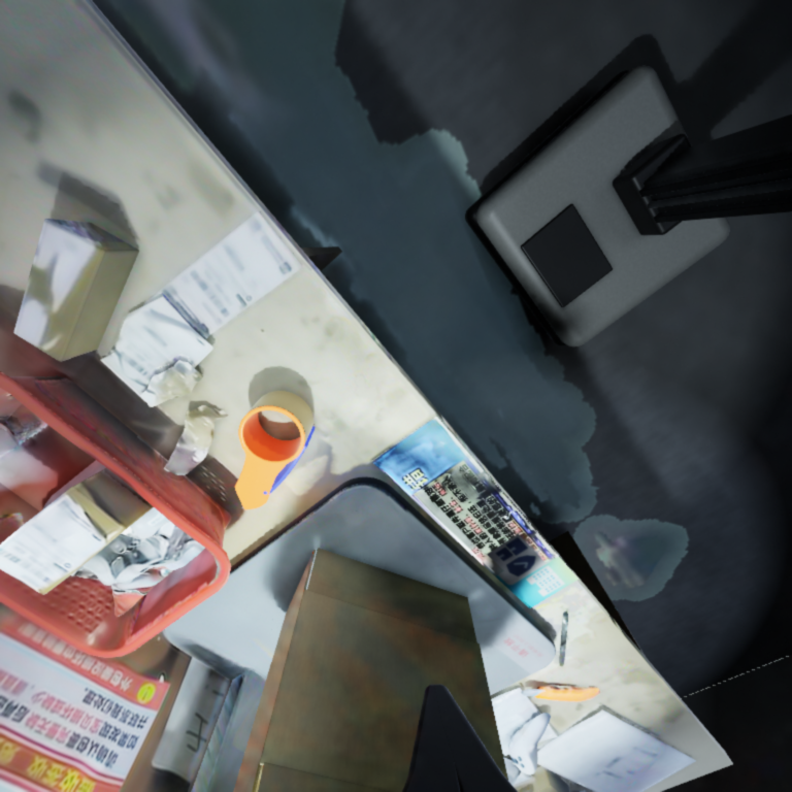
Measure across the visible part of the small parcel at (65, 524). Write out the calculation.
Real span ≈ 7.4 cm
Edge pixels: (49, 504), (92, 556)
Apparent span = sqrt((92 - 49)^2 + (556 - 504)^2) = 67 px
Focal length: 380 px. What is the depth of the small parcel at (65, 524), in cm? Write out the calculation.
Depth = focal length * real span / apparent span = 380 * 7.4 / 67 = 42.0 cm
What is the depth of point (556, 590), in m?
0.640
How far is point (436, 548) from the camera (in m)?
0.570
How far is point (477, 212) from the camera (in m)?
0.958
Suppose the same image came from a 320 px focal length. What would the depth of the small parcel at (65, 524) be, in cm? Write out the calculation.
Depth = focal length * real span / apparent span = 320 * 7.4 / 67 = 35.3 cm
